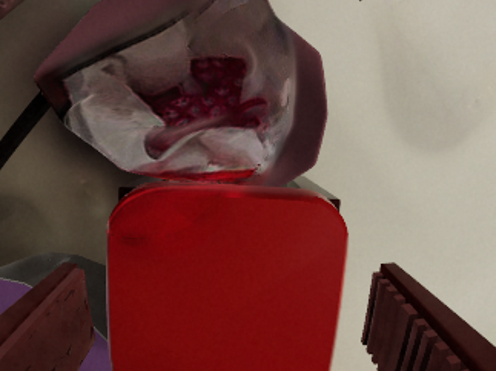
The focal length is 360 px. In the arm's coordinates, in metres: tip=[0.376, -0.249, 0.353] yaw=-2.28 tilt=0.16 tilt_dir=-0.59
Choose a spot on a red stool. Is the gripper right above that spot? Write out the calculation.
Red stool: at (185, 281)
Spot straight below the gripper: (235, 203)
Offset right in the image ≈ -0.058 m
Offset up in the image ≈ -0.091 m
Image right, in the arm's axes = (cos(yaw), sin(yaw)) = (cos(-2.28), sin(-2.28)) = (-0.651, -0.759)
Image up, in the arm's axes = (-sin(yaw), cos(yaw)) = (0.759, -0.651)
Move = offset right × image right + offset up × image up = -0.058 × (-0.651, -0.759) + (-0.091) × (0.759, -0.651) = (-0.031, 0.103) m
Target = tip + move = (0.376, -0.249) + (-0.031, 0.103) = (0.345, -0.146) m
Length of the move = √((-0.031)² + 0.103²) = 0.108 m
Lined up (within 0.02 m)? 0.108 ≥ 0.02, so no
